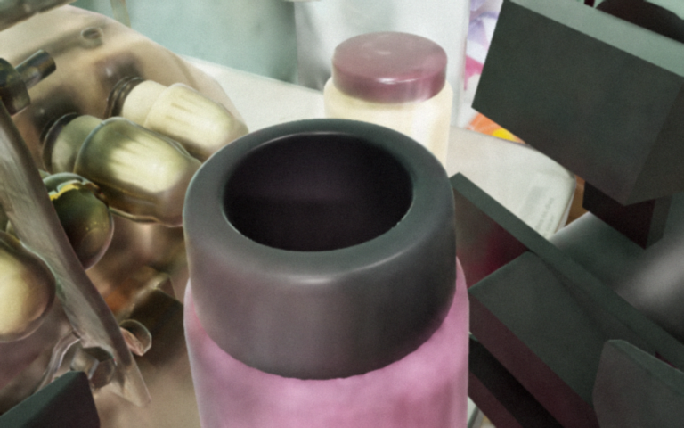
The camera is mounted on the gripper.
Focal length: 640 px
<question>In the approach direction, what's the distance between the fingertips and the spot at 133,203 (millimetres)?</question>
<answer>90 millimetres.</answer>
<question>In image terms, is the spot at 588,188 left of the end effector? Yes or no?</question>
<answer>No.</answer>
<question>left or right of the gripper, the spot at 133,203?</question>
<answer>Left.</answer>
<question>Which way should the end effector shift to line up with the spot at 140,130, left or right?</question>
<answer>Left.</answer>
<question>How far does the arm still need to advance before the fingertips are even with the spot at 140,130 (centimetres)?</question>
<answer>10.8 centimetres.</answer>
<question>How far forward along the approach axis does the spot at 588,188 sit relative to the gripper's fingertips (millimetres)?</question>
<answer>61 millimetres.</answer>
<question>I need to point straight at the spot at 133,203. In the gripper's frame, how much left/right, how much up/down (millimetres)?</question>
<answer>63 millimetres to the left, 12 millimetres down.</answer>
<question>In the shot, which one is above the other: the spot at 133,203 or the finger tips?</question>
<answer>The spot at 133,203.</answer>
